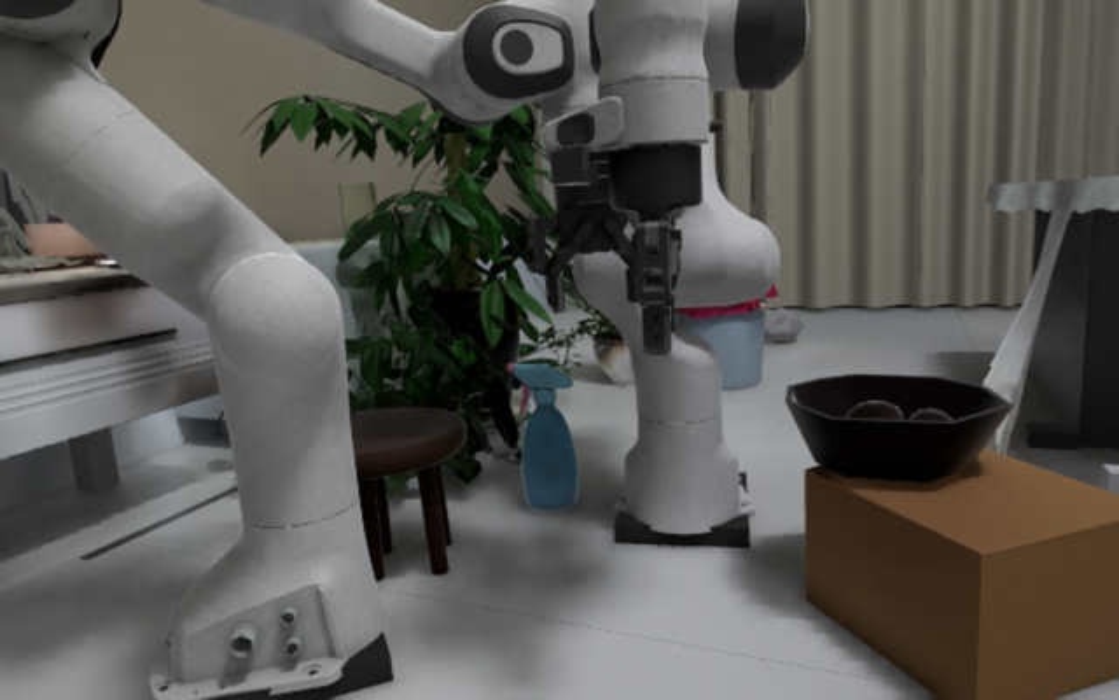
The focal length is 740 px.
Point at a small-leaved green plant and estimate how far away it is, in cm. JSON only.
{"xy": [604, 324], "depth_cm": 185.3}
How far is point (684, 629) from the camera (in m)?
0.766
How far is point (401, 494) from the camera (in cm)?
120.1
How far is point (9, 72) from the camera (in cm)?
56.3
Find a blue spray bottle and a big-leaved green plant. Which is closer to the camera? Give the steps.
Blue spray bottle: at (541, 475), depth ≈ 107.6 cm
Big-leaved green plant: at (457, 263), depth ≈ 154.6 cm
Comparison: 107.6 < 154.6
Answer: blue spray bottle
